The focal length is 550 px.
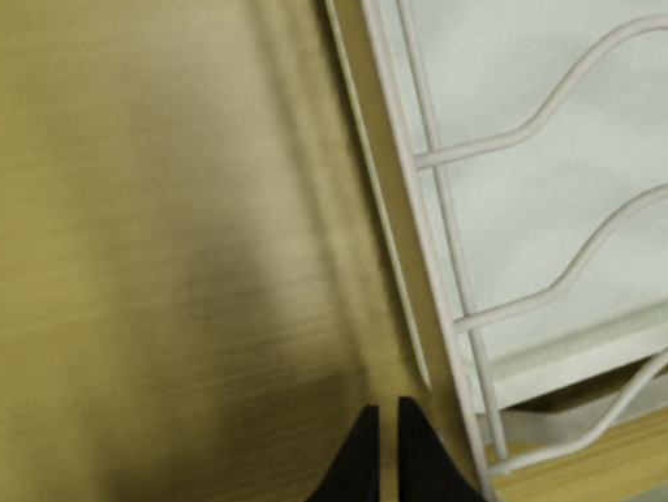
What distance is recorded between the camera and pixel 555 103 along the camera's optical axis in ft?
0.363

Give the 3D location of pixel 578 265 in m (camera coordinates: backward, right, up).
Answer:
(-0.116, 0.054, -0.003)

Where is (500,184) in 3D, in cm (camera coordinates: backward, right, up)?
(-15.9, 5.0, 1.9)

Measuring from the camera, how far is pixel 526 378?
157 millimetres

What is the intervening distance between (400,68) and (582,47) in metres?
0.055

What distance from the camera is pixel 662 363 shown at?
4.72 inches

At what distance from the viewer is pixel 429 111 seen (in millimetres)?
110

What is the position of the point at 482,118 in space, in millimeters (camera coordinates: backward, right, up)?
(-156, 43, 37)

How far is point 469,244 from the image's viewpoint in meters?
0.160

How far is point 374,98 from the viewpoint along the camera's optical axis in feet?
0.282

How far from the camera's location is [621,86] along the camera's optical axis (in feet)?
0.532

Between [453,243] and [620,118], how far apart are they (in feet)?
0.290

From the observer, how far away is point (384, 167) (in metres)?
0.092

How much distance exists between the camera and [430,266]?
0.084m
